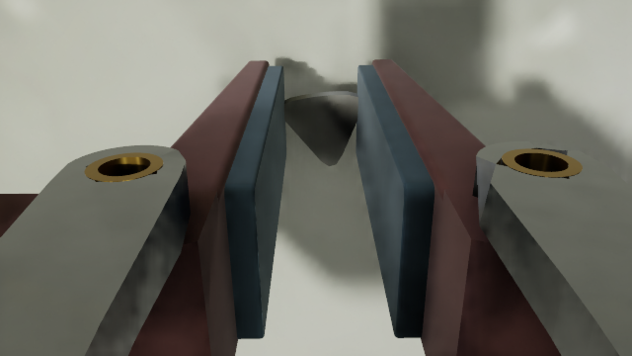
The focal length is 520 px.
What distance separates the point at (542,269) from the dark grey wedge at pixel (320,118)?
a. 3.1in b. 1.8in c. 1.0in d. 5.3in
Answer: a
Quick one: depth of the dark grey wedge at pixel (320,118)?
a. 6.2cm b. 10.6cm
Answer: b
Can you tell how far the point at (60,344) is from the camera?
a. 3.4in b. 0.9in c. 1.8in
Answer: b
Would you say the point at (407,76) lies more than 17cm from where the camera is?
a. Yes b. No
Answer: b
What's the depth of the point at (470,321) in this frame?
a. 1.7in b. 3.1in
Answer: a
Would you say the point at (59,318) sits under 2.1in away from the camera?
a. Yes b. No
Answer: a
